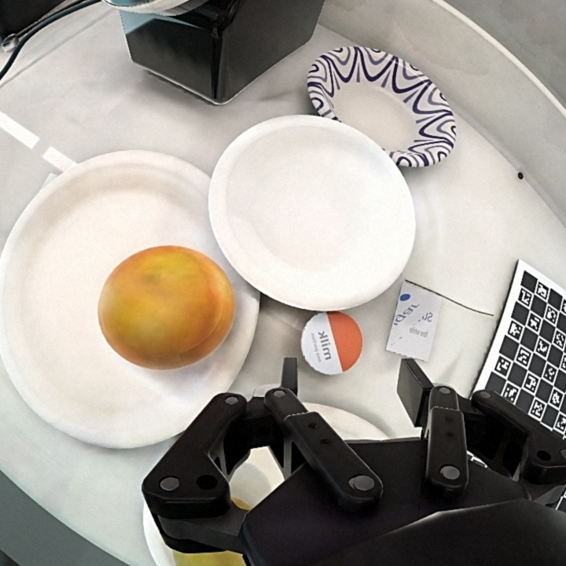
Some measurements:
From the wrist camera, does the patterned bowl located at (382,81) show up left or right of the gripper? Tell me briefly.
Right!
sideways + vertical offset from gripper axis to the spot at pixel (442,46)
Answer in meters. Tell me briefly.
It's 0.126m right and 0.287m up.
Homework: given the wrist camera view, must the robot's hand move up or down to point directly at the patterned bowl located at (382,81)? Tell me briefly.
Move the hand up.
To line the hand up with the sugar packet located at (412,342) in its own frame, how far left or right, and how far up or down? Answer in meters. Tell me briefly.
It's 0.068m right and 0.015m down.
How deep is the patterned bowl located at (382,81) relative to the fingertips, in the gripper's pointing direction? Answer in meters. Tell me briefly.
Around 0.163m to go.
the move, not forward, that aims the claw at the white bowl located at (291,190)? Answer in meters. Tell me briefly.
It needs 0.032m left and 0.107m up.
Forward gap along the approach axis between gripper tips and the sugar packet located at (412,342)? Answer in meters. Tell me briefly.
About 0.079m along the axis.
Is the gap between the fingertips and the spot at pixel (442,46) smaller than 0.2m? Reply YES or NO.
NO
